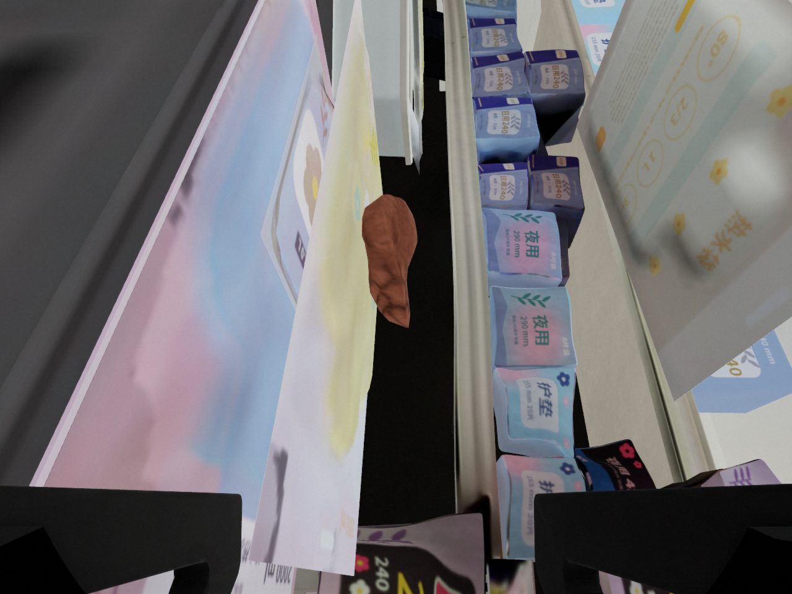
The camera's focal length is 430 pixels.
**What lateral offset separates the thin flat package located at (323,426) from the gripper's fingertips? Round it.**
1in left

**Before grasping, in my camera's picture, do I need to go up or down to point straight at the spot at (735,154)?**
up

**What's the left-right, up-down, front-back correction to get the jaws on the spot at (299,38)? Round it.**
2in left, 8in up, 6in forward

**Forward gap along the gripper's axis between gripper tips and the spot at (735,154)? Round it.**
6in

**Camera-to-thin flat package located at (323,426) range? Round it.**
7in

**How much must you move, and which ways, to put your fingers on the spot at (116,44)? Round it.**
5in left, 7in up, 5in forward

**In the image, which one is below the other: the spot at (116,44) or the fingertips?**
the fingertips

